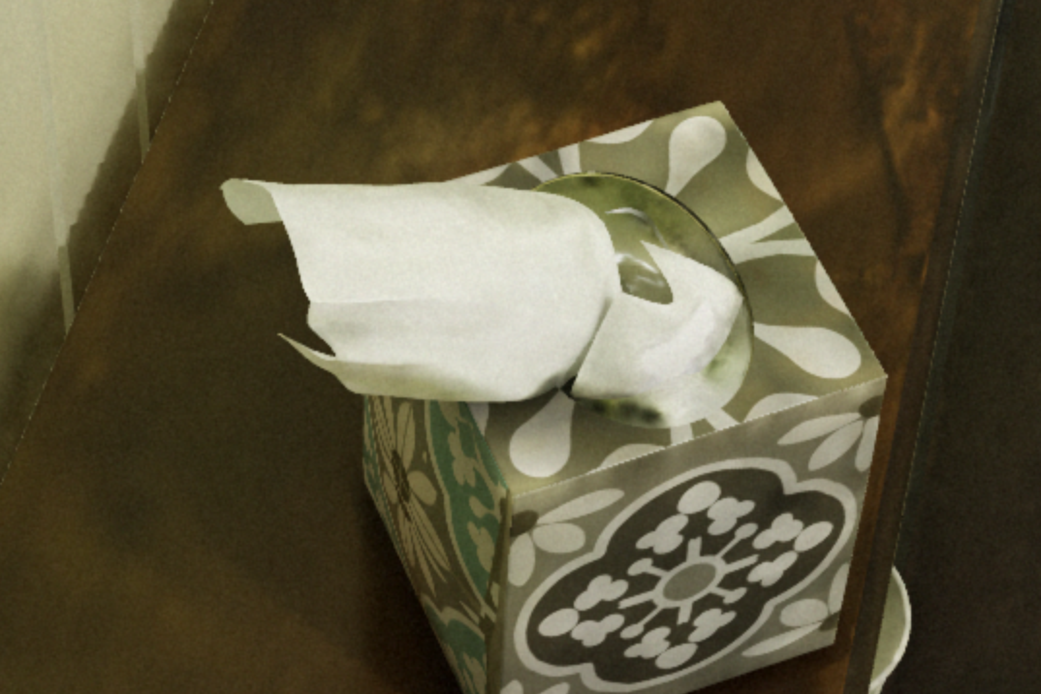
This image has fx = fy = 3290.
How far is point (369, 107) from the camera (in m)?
1.133
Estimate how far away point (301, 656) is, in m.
0.975
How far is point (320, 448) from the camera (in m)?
1.029
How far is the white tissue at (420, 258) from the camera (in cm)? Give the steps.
Physical span ≈ 5.8 cm
Endpoints: (418, 398), (422, 182)
Span in the image = √((422 - 418)² + (398 - 182)²) = 216 px
Depth = focal length · physical span / span in the image = 3290 · 5.8 / 216 = 88.3 cm
